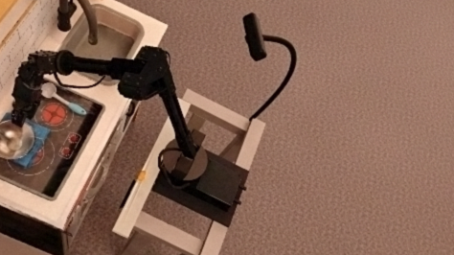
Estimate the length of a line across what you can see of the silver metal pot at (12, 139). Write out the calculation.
True size: about 9.3 cm
Edges: (6, 119), (18, 158)
Size in the image = sqrt((18 - 6)^2 + (158 - 119)^2) = 41 px
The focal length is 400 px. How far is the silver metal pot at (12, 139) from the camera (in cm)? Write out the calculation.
Depth = focal length * true size / size in the image = 400 * 9.3 / 41 = 90.7 cm
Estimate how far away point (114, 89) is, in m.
1.060
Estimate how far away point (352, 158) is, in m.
1.949
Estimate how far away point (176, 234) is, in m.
0.953
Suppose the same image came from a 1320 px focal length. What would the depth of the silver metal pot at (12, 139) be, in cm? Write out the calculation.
Depth = focal length * true size / size in the image = 1320 * 9.3 / 41 = 299.4 cm
